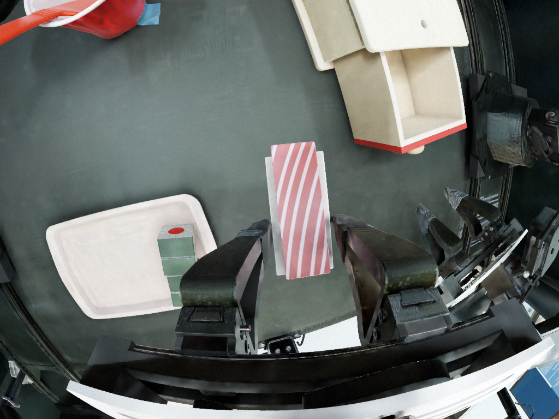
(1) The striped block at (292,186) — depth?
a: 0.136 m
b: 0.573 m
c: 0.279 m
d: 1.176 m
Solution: a: 0.136 m
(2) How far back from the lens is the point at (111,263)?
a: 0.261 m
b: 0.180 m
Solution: a: 0.261 m
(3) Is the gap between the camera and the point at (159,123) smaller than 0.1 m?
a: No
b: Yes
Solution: a: No
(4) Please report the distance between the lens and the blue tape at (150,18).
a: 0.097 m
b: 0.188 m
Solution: b: 0.188 m
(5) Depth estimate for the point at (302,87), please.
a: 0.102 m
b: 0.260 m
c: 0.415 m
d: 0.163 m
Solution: b: 0.260 m
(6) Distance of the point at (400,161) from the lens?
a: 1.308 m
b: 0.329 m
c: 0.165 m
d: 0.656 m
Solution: b: 0.329 m
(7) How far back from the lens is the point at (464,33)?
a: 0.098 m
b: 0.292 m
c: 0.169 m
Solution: c: 0.169 m
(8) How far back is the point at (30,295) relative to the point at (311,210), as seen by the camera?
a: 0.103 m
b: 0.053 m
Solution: a: 0.103 m
